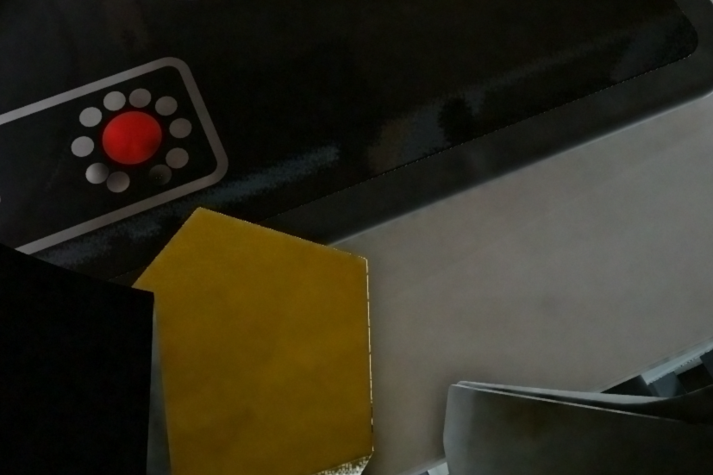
Query: gap between jaw tips and the spot at pixel (472, 311), in centimetres?
Result: 4.8 centimeters
Query: How far must the end effector move forward until its tips are level with the spot at pixel (220, 84), in centimetres?
Result: 6.1 centimeters
Query: For alignment with the spot at pixel (511, 278), would you move the gripper left or right?
Result: right
Query: The spot at pixel (511, 278): how far in front of the fingers, along the direction the hand points, in centimetres?
Result: 3.2 centimeters
